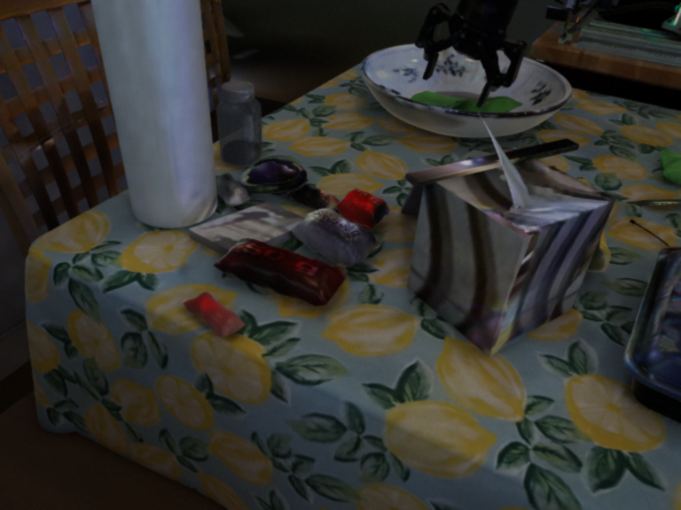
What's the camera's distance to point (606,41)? About 1.072 m.
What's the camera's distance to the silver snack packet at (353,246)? About 0.561 m.
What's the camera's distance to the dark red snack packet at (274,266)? About 0.534 m.
